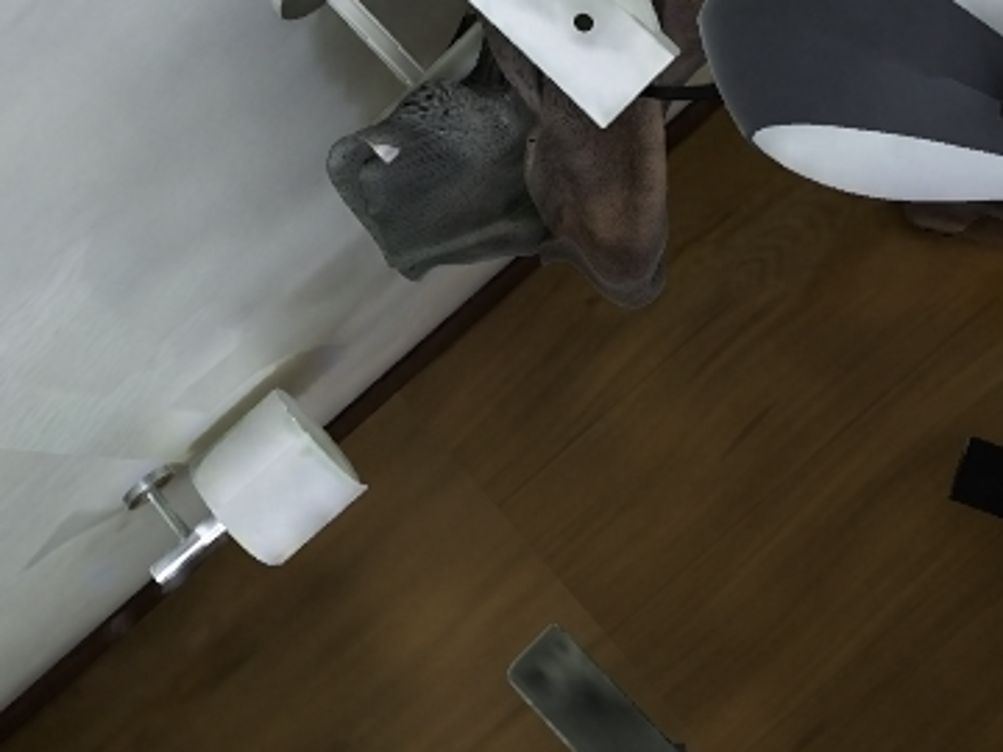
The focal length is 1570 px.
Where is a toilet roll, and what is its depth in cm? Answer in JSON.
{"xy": [299, 472], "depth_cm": 128.6}
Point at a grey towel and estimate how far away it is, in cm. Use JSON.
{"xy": [449, 221], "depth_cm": 87.6}
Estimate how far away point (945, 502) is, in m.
1.673
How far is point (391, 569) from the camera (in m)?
1.795
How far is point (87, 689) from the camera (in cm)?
185.1
